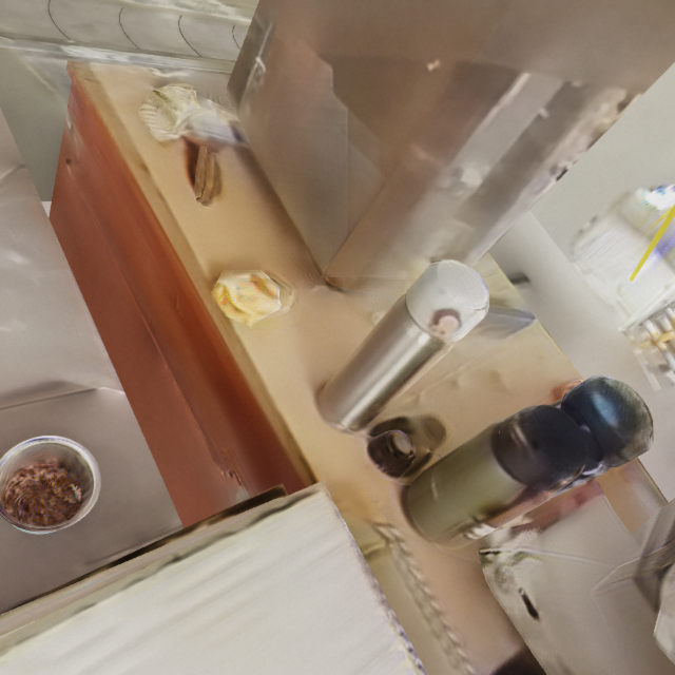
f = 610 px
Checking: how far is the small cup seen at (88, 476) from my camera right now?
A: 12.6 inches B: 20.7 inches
B
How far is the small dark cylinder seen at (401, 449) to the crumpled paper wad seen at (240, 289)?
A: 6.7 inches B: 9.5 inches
B
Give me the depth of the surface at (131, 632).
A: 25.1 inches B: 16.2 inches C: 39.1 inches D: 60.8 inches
B
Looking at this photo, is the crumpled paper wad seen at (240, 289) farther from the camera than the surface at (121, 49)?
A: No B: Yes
A
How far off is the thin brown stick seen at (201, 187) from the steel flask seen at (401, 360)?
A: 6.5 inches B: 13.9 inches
B
